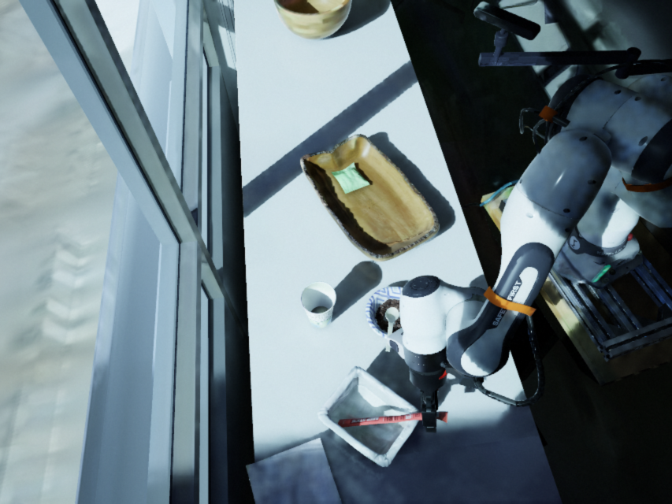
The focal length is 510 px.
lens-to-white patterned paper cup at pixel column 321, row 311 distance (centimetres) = 134
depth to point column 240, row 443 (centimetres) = 166
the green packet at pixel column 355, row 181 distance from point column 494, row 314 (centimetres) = 81
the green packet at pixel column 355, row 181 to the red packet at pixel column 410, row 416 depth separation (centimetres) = 44
